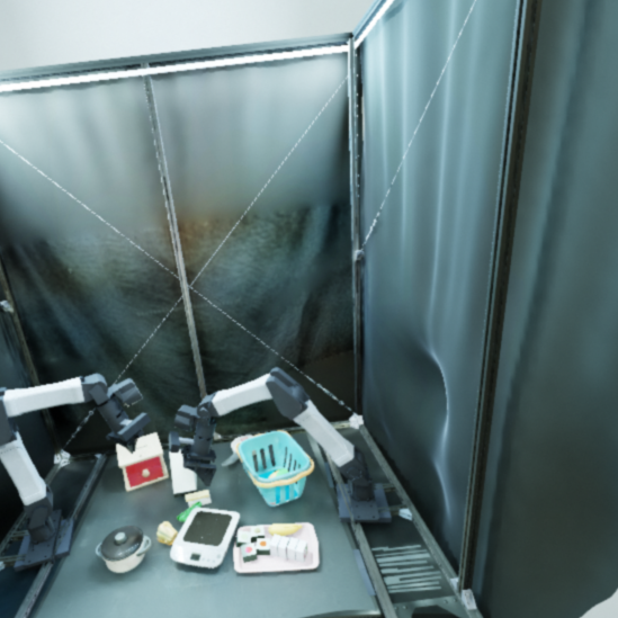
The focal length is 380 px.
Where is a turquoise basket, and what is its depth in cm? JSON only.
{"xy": [283, 487], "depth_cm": 114.0}
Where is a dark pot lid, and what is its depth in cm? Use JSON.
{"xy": [110, 548], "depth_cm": 101.2}
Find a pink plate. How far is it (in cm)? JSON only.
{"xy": [284, 564], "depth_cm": 98.7}
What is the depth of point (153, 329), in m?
1.381
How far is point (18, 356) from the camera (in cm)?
135.1
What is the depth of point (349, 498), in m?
1.157
